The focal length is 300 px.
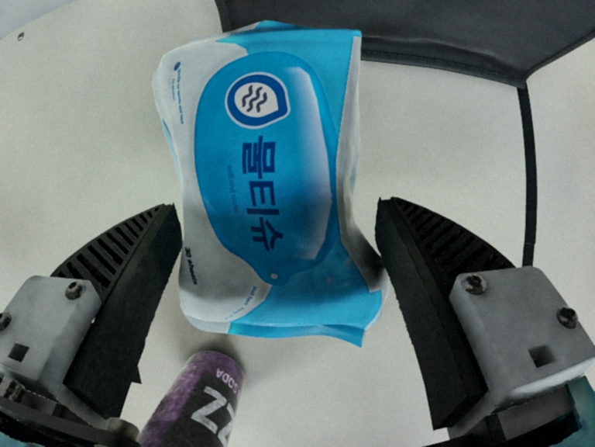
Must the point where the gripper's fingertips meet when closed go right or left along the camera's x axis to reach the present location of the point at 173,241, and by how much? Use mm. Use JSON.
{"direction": "left", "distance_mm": 43}

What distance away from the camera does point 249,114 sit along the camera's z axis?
0.09 m

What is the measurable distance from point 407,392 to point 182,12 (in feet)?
1.41

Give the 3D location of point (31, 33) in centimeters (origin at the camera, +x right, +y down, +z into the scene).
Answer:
(-34.6, -24.6, 21.8)

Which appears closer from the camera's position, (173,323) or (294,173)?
(294,173)

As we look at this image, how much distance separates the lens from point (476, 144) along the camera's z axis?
23.2 centimetres

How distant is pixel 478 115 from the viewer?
0.23 m

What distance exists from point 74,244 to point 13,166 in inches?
5.54

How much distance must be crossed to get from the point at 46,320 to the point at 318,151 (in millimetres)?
91

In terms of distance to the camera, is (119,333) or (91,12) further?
(91,12)

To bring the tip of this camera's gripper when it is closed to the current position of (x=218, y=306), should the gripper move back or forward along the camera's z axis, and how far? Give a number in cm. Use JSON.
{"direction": "back", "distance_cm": 2.1}

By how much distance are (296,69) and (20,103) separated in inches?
14.52

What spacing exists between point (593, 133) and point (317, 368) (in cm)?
43.4

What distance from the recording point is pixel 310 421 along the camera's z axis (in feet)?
0.81

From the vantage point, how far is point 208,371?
20.3 cm

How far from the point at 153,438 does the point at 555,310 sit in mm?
186

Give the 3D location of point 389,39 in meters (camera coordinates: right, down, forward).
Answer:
(0.077, -0.155, 0.209)

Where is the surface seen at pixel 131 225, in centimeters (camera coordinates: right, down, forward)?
(-6.7, 0.1, 10.8)

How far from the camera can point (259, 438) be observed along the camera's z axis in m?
0.25

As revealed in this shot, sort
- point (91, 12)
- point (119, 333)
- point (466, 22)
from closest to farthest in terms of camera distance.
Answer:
point (119, 333) < point (466, 22) < point (91, 12)

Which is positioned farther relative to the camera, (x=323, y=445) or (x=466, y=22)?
(x=323, y=445)

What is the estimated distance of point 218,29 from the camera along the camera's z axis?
22.4 centimetres

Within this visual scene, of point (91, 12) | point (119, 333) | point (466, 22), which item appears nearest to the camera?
point (119, 333)

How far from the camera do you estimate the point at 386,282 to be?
0.372ft

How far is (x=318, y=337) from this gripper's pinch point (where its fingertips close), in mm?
153

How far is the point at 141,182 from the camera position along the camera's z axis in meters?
0.23

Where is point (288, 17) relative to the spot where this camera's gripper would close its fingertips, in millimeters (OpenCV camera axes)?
(3, -153, 58)
